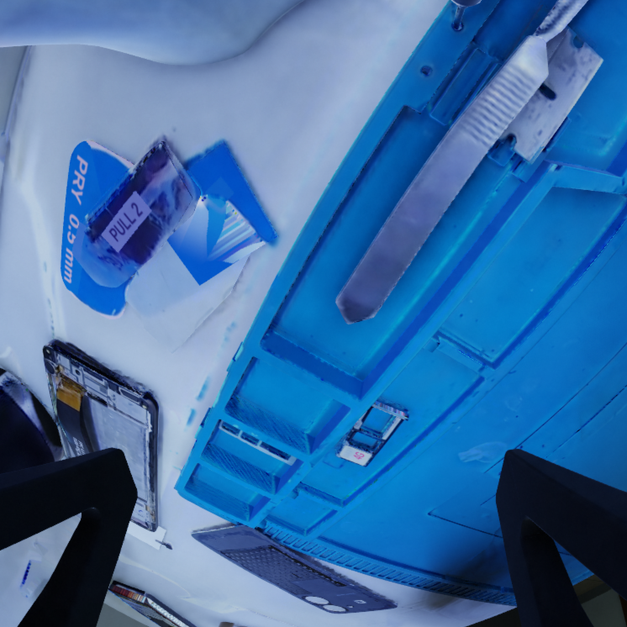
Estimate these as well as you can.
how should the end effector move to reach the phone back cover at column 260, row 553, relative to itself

6 cm left, 17 cm down, 11 cm forward

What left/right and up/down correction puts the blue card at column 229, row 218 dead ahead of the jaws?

3 cm left, 5 cm up

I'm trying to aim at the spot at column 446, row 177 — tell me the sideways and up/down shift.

3 cm right, 6 cm up

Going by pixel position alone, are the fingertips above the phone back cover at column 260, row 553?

yes

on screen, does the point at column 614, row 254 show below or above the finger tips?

above

